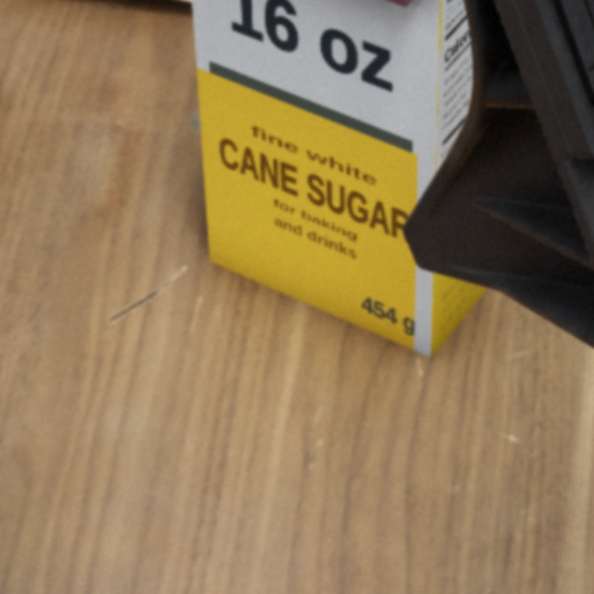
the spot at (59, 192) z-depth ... 0.909 m.
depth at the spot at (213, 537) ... 0.786 m.
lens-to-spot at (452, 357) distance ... 0.842 m.
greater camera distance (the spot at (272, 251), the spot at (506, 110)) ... The spot at (272, 251).
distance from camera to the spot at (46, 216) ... 0.899 m.
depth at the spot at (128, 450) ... 0.814 m.
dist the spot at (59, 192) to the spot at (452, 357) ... 0.174 m.
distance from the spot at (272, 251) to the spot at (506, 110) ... 0.370 m.
